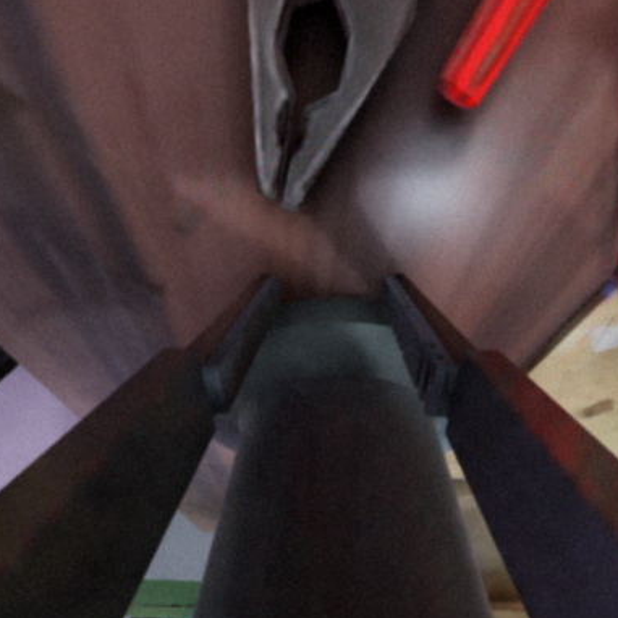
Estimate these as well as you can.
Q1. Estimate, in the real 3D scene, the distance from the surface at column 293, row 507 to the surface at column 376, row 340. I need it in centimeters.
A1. 6 cm

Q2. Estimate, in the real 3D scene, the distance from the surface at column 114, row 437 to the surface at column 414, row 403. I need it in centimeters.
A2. 11 cm

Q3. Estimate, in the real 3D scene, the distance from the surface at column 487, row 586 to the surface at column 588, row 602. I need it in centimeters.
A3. 30 cm

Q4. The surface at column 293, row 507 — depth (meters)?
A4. 0.08 m

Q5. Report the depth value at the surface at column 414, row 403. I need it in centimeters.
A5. 11 cm

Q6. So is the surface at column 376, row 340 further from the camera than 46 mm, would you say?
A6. yep

